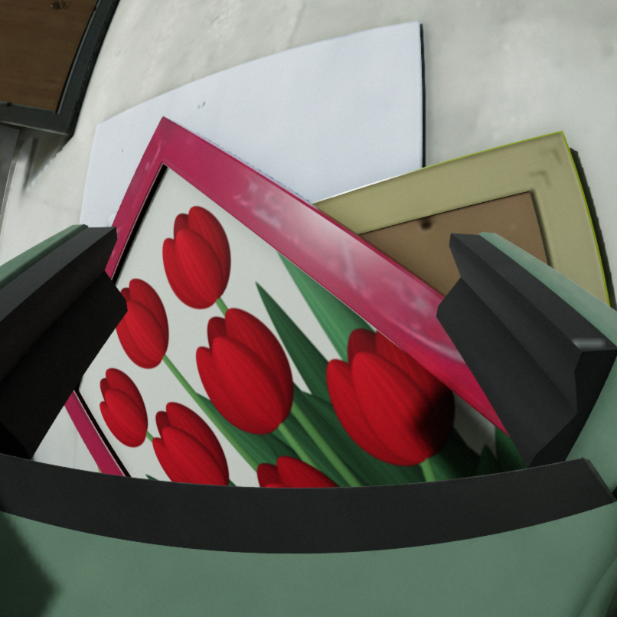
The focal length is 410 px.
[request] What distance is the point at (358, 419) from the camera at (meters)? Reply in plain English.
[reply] From the lens, the point at (358, 419) is about 0.168 m away.
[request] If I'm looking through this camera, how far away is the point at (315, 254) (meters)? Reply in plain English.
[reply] From the viewpoint of this photo, the point at (315, 254) is 0.174 m away.
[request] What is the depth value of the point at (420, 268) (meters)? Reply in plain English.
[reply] From where the picture was taken, the point at (420, 268) is about 0.166 m away.
